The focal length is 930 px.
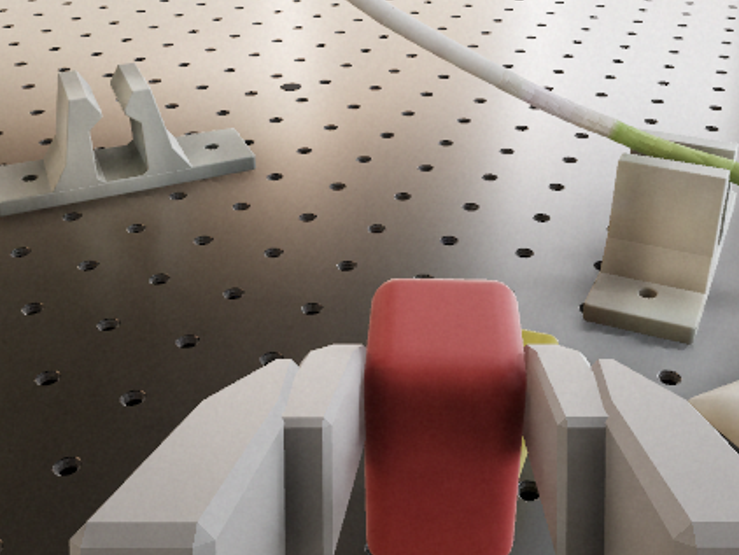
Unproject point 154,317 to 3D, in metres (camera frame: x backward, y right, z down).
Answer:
(-0.272, -0.060, 0.011)

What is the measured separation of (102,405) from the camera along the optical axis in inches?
9.43

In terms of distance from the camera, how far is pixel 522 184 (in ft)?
1.110

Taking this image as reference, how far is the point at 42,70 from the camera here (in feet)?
1.506

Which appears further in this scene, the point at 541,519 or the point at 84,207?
the point at 84,207

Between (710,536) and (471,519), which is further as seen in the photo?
(471,519)

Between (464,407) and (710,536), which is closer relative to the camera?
(710,536)

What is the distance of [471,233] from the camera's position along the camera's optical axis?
12.12 inches

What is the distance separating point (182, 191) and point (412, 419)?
21.4 centimetres

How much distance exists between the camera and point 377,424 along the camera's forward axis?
0.488 ft

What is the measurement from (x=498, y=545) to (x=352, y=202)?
0.185 meters

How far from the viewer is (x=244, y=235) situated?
0.312m

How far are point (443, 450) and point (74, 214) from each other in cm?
21.8

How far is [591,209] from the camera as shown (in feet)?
1.051

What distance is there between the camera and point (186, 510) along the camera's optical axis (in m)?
0.082

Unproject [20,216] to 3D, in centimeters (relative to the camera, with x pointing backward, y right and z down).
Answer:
(-32.8, -11.9, -2.1)

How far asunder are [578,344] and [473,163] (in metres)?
0.120
